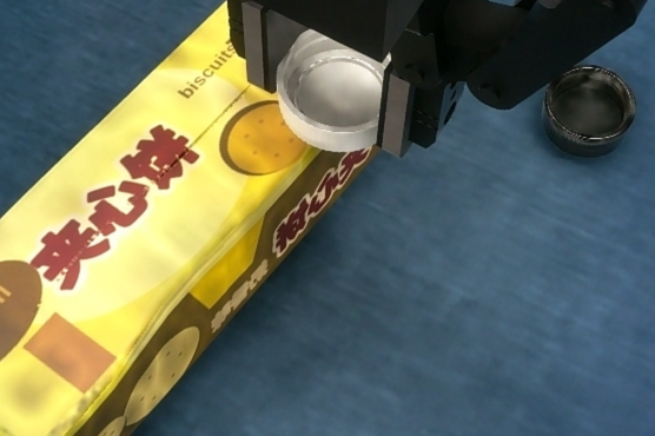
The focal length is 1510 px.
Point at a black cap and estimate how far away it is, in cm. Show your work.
Pixel: (589, 116)
Opposite edges: (573, 155), (602, 67)
Size in pixels = √((602 − 573)² + (155 − 67)²) = 93 px
True size ≈ 2.9 cm
Depth = focal length × true size / size in pixels = 1510 × 2.9 / 93 = 47.1 cm
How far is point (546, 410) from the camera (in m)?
0.418
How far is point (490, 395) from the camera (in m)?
0.420
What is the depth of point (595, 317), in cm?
43.2
